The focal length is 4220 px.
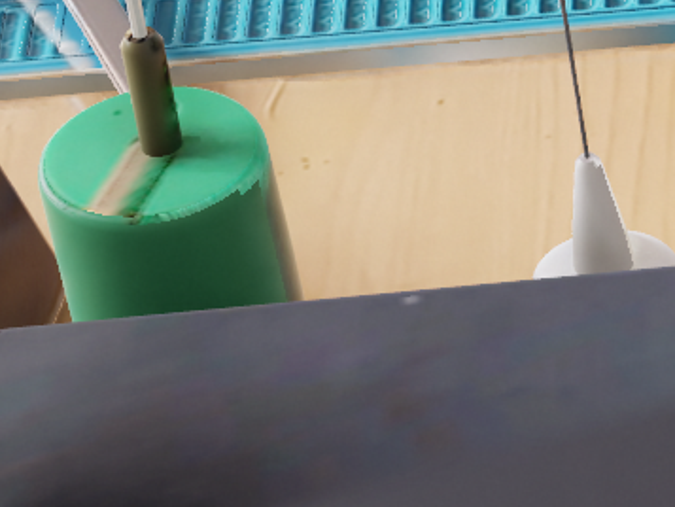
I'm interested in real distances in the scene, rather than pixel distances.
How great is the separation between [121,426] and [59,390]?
12mm

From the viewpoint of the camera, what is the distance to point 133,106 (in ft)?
1.963

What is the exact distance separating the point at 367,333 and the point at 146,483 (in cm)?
3.7

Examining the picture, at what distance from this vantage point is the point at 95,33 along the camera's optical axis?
830 mm

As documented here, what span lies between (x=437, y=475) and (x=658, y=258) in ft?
0.324

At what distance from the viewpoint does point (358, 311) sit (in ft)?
1.838

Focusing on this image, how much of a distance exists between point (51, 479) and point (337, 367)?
40 millimetres

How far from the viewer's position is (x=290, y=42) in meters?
0.833

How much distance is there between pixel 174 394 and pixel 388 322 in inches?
1.17

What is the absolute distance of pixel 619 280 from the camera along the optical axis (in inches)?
21.93

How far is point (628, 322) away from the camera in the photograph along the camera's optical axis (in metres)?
0.551

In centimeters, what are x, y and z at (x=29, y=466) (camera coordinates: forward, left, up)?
(54.7, 4.0, -2.8)

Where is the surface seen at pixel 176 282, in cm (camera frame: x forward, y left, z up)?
(59.7, 2.3, -0.4)

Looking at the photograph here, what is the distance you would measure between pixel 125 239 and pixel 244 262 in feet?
0.061

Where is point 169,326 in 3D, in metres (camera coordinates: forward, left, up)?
(0.564, 0.022, -0.010)

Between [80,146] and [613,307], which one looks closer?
[613,307]

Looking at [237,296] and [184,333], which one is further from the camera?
[237,296]

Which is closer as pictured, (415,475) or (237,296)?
(415,475)

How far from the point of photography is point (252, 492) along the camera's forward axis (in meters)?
0.537

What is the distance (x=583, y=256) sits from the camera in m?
0.618

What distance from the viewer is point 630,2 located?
2.704ft
